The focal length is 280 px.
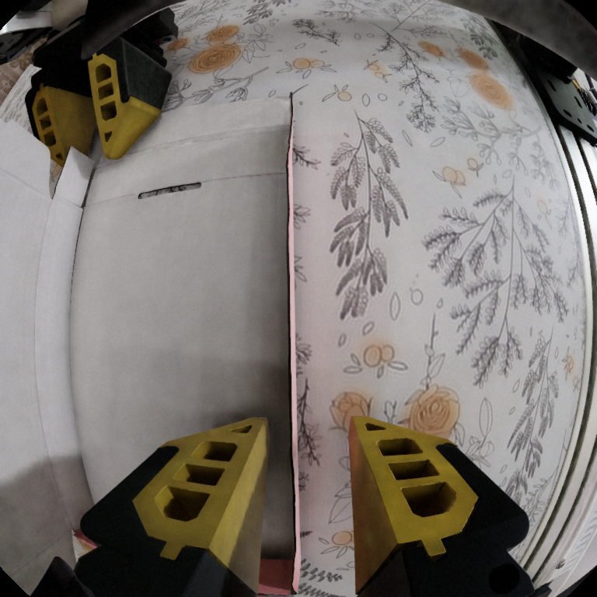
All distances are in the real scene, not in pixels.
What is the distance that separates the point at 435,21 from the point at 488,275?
24.7 centimetres

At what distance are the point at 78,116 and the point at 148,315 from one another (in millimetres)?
146

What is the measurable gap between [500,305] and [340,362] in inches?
3.37

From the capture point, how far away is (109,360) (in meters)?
0.115

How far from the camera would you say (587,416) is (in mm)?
100

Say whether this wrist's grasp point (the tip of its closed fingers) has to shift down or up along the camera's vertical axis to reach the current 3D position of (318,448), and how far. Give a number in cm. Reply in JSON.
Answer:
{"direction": "down", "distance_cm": 1.9}

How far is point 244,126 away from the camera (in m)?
0.125

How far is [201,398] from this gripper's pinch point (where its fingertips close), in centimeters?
5.0

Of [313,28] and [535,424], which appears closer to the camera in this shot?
[535,424]

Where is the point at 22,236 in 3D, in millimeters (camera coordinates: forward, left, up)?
(83, 133, 30)

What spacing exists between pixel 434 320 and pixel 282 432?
0.082 meters

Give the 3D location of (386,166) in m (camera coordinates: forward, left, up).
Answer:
(0.121, -0.044, 0.065)

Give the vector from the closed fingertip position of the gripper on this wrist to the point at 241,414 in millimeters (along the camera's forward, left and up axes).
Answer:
(17, 28, -3)

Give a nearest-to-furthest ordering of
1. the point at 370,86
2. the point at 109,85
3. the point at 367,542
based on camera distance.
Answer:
the point at 367,542
the point at 109,85
the point at 370,86

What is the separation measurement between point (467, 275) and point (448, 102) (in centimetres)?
11.3

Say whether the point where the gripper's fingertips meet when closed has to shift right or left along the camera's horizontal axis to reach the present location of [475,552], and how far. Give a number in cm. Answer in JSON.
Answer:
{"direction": "right", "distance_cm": 2.4}

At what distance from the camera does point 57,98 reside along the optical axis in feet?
0.288

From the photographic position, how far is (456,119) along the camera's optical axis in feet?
0.405

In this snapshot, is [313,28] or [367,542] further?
[313,28]

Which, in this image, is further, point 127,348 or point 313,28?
point 313,28

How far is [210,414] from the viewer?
4.33 inches

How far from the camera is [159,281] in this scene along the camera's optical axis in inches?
4.63

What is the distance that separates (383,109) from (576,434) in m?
0.240

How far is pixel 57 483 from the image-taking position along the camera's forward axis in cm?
8.4

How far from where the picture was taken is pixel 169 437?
10.9 cm

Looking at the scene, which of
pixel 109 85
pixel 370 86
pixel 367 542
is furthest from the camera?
pixel 370 86

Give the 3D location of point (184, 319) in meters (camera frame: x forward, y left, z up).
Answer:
(0.115, 0.050, -0.009)
